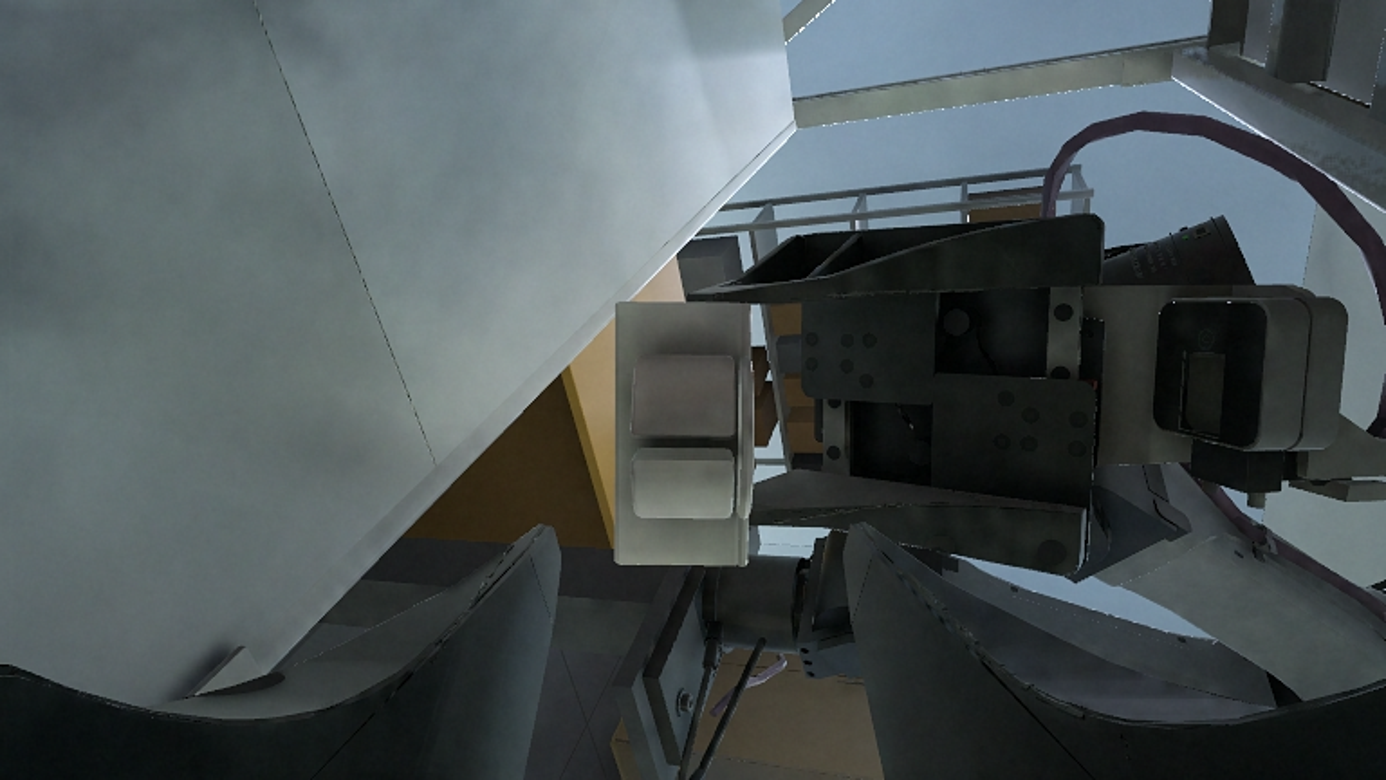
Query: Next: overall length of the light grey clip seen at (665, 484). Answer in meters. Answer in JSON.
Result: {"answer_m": 0.060}
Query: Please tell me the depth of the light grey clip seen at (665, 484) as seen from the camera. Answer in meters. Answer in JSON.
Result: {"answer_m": 0.162}
